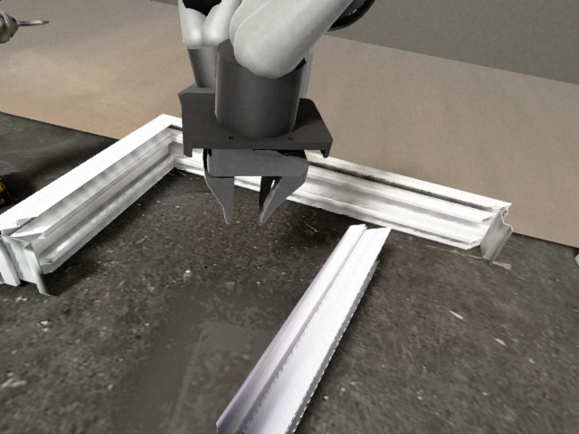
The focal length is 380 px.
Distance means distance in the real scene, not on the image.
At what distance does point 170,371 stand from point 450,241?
384 mm

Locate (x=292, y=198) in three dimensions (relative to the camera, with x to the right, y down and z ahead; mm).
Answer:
(5, -27, 547)

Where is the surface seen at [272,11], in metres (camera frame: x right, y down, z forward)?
(-0.009, -0.109, 0.202)

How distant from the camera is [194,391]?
0.314 metres

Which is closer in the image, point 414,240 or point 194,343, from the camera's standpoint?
point 194,343

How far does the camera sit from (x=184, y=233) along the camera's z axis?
1.519ft

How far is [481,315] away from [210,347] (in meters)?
0.295

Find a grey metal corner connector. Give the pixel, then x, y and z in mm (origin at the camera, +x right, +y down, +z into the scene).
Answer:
(496,238), at (258, 27, 475)

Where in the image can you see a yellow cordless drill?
[12, 26]

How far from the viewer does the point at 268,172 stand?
0.268m

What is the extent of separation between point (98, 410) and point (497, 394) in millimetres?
342

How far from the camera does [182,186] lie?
539 mm

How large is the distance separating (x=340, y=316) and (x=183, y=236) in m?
0.232

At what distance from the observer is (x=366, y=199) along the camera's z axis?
0.529 meters

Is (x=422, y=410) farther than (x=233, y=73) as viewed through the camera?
Yes

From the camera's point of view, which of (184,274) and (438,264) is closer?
(184,274)

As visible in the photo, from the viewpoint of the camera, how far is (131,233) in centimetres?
45.1

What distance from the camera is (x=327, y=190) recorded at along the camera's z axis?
0.538 meters

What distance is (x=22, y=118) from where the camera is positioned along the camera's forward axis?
2.078 ft
